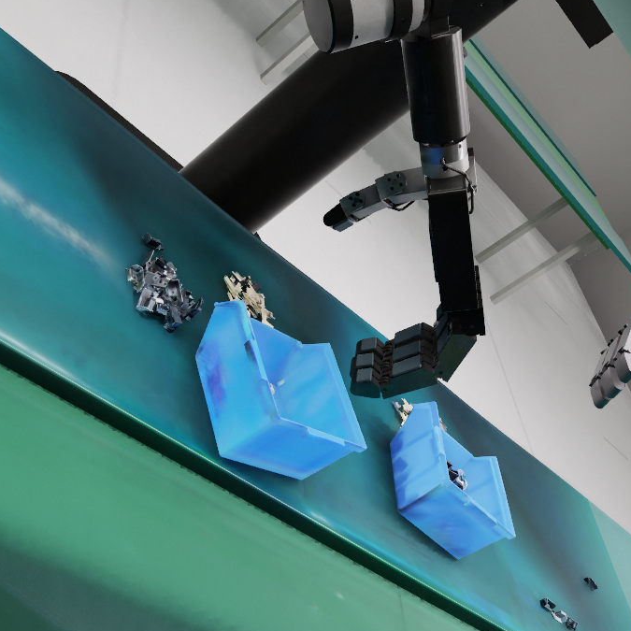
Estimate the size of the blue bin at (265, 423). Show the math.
True size ≈ 16.7 cm
Edge pixels: (239, 300), (303, 479)
Size in the image = √((303 − 239)² + (479 − 300)²) = 190 px
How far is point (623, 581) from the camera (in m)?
1.338
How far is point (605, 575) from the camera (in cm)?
128.8
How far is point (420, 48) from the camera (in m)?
0.714
